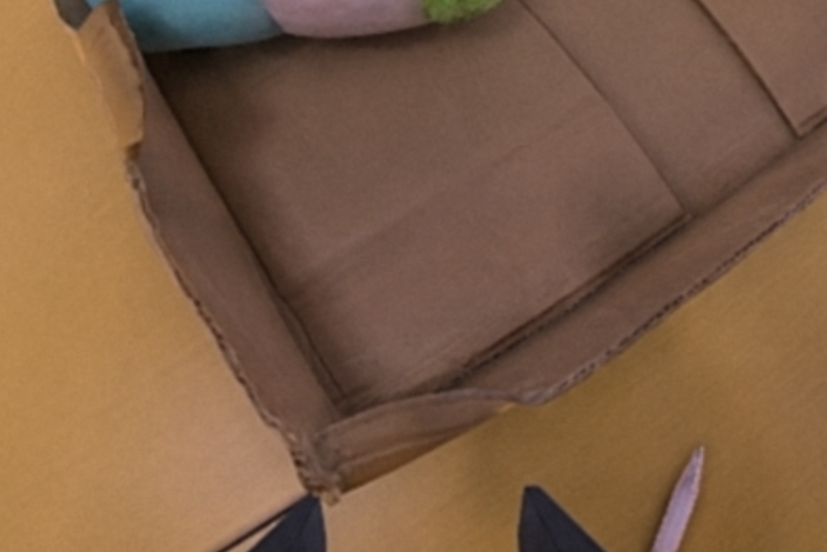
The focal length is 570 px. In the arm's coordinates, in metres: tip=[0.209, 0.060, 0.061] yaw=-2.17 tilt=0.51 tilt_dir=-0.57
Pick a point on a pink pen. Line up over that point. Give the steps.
Pink pen: pixel (682, 487)
Spot straight below the gripper: (429, 432)
Gap right in the picture ≈ 0.115 m
Gap up in the picture ≈ -0.026 m
Picture right, in the arm's axes = (cos(yaw), sin(yaw)) = (cos(-2.17), sin(-2.17)) = (-0.564, -0.826)
Picture up, in the arm's axes = (-sin(yaw), cos(yaw)) = (0.826, -0.564)
Move = gap right · picture right + gap up · picture up = 0.115 · (-0.564, -0.826) + (-0.026) · (0.826, -0.564) = (-0.086, -0.080) m
Target = tip + move = (0.209, 0.060) + (-0.086, -0.080) = (0.123, -0.020) m
Distance to move = √((-0.086)² + (-0.080)²) = 0.117 m
Lined up to begin with (within 0.02 m)? 0.117 ≥ 0.02, so no
